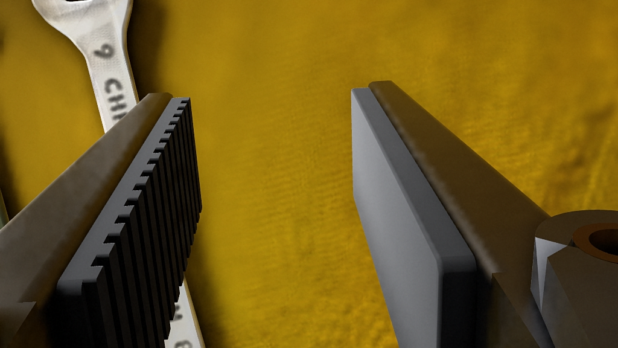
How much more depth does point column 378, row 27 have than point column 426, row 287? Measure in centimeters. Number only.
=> 10.3
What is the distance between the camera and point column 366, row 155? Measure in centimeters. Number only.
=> 9.4
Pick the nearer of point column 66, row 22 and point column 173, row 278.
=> point column 173, row 278
